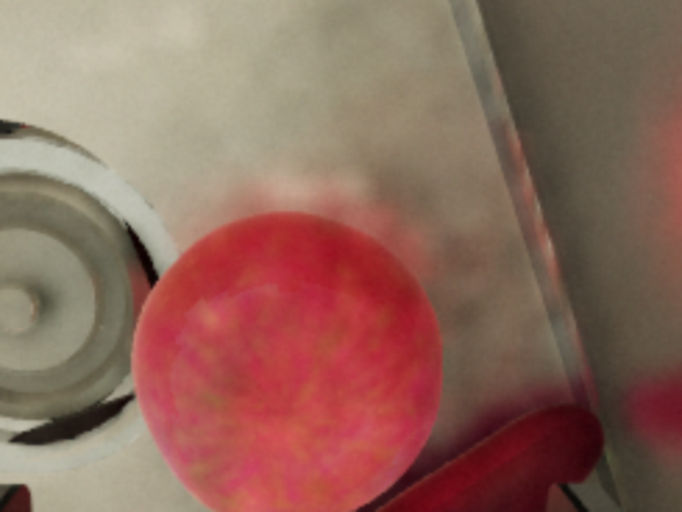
**Could you work out the distance between the sink strainer @ <9, 318> and the red fruit @ <232, 352>?**
About 9.7 cm

**How far from the camera would you say the sink strainer @ <9, 318> is?**
About 26.4 cm

**The red fruit @ <232, 352> and the spot at <624, 427>: how much farther off is the second one?**
About 6.3 cm

**How far back from the lens is the spot at <441, 274>?**
About 27.8 cm

**Which sits in front relative to the camera, the spot at <321, 374> or the spot at <65, 510>?**
The spot at <321, 374>

**How much more distant from the viewpoint is the spot at <129, 251> than the spot at <204, 363>?**
About 7.1 cm

**Check whether the distance from the camera to the spot at <185, 346> is below 50 cm. (Y/N)**
Y

